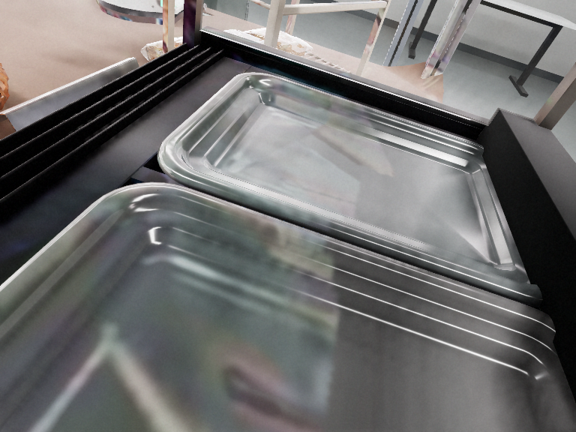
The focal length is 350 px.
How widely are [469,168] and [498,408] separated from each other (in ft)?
0.722

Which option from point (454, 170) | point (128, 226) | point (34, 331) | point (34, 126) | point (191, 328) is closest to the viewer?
point (34, 331)

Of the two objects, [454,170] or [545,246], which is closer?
[545,246]

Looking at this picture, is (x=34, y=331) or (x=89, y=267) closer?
(x=34, y=331)

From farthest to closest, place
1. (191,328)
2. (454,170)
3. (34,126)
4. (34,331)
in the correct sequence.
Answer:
(454,170), (34,126), (191,328), (34,331)

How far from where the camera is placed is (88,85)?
1.079ft

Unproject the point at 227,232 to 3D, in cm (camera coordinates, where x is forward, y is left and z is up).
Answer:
(18.5, 3.2, -0.9)

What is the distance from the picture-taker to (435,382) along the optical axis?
6.25 inches

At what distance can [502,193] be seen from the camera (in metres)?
0.269

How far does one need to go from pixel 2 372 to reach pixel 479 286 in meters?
0.216

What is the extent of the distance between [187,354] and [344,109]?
26.4cm

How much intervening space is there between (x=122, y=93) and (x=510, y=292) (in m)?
0.279

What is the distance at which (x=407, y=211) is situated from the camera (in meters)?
0.252

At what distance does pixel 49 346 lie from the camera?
0.127m

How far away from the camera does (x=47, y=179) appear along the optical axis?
17.6 cm

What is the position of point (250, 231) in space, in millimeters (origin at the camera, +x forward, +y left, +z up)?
(185, 20, -8)

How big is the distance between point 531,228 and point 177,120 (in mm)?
247

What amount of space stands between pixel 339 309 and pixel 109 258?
11.1 centimetres

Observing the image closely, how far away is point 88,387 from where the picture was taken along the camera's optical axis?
0.412 feet

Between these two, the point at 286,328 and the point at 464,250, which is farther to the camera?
the point at 464,250

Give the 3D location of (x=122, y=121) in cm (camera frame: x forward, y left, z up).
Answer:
(22.3, 10.5, 6.0)

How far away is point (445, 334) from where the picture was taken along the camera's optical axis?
0.175m

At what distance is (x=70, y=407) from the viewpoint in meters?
0.120
